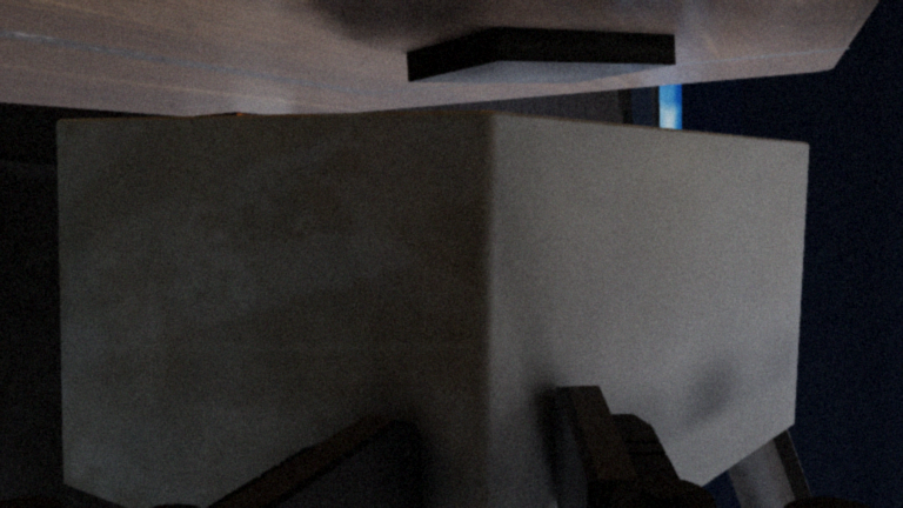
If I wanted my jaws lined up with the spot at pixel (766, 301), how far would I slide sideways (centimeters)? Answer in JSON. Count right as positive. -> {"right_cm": 7.3}
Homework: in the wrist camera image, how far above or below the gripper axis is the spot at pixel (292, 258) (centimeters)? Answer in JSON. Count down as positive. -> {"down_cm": -3.0}
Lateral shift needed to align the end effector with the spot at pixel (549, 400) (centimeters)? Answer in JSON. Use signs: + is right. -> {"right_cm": 1.1}
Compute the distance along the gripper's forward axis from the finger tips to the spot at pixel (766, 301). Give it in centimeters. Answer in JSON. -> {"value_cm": 9.2}
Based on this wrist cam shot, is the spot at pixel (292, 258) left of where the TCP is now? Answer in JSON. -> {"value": true}
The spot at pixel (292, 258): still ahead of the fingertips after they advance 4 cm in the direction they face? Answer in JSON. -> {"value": false}
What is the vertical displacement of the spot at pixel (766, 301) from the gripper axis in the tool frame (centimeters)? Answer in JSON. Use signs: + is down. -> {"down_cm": -0.1}
